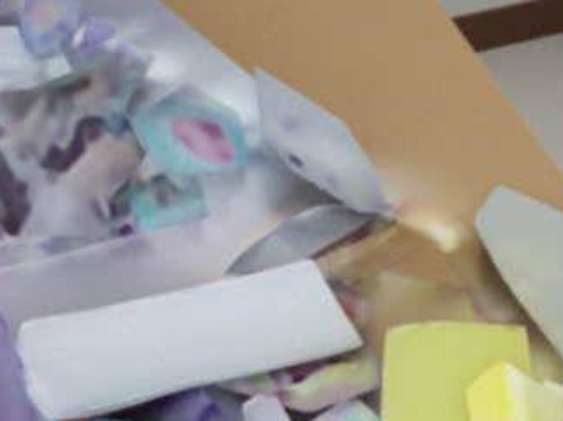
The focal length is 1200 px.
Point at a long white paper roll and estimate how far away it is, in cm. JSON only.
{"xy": [178, 351], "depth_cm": 56.9}
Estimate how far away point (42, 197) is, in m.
0.725
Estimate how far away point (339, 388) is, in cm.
57.3
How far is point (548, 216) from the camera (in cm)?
67.7
